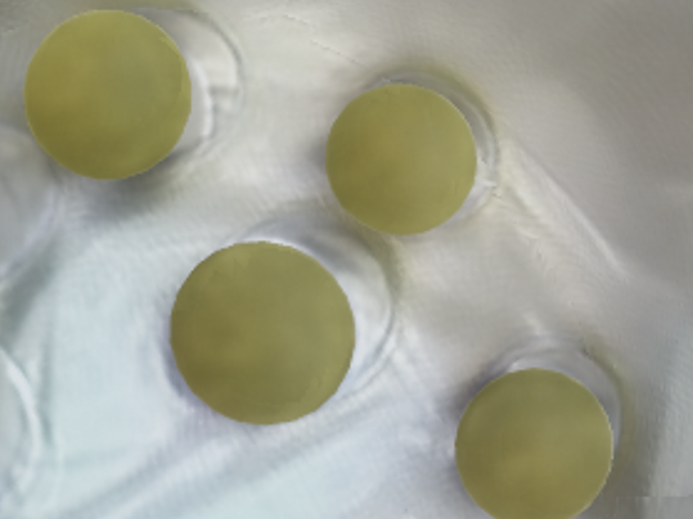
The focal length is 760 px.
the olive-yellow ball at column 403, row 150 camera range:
15.2 cm
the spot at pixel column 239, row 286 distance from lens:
13.6 cm
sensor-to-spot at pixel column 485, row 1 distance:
15.5 cm
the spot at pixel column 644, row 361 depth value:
16.8 cm
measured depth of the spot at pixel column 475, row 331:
18.0 cm
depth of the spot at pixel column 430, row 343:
17.7 cm
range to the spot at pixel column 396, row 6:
16.5 cm
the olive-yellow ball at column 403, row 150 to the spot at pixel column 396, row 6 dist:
3.7 cm
